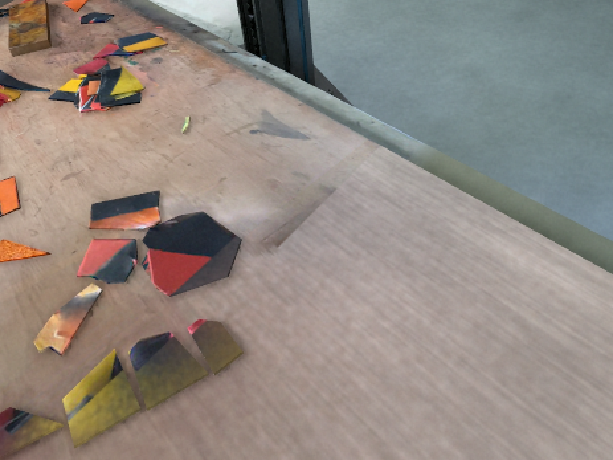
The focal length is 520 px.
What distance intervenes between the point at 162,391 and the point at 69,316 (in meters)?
0.11

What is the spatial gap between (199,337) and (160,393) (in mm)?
46

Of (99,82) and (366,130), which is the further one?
(99,82)

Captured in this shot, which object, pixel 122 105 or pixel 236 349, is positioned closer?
pixel 236 349

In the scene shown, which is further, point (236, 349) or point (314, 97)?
point (314, 97)

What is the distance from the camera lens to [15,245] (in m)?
0.45

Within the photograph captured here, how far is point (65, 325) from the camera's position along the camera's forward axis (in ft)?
1.28

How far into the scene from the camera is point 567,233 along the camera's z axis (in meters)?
0.44

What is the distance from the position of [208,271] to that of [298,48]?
0.84m

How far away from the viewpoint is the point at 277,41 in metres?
1.07

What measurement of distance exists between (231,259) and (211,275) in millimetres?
21

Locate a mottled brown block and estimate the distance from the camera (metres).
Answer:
[20, 39], 0.715 metres

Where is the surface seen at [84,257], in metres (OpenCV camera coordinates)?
(-0.185, 0.023, 0.437)

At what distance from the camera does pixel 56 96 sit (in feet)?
2.04

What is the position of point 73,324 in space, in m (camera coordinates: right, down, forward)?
(-0.174, 0.070, 0.392)

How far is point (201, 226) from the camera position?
451 mm

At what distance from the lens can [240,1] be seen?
1111mm

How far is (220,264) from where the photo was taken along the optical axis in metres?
0.42
